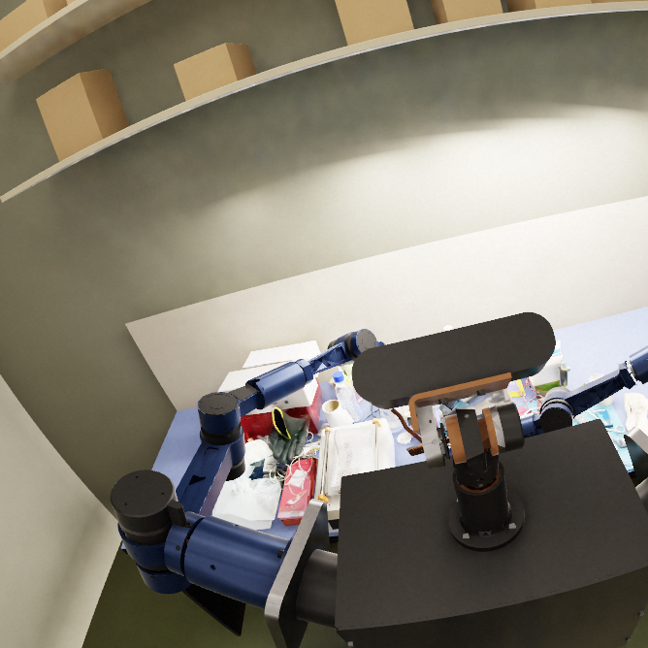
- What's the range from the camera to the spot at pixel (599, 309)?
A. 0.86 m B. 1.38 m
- B
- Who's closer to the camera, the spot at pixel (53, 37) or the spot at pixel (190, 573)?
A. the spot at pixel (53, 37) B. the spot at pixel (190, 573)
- B
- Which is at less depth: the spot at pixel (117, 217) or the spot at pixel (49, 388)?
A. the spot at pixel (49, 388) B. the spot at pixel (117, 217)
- B
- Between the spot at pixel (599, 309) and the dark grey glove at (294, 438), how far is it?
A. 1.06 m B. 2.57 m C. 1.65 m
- A
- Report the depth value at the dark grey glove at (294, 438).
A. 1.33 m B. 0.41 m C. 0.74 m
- A
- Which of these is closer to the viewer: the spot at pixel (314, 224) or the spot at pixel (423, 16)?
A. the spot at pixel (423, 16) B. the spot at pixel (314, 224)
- A
